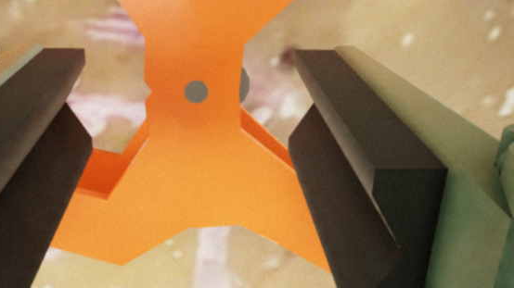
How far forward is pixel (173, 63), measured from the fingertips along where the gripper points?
0.3 in
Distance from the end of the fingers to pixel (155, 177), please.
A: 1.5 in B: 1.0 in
B
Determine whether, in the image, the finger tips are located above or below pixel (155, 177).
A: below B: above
B
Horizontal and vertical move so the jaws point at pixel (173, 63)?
0.1 in left / 0.2 in up
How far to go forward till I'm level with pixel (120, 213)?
0.3 in
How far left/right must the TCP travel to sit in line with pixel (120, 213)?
0.7 in left
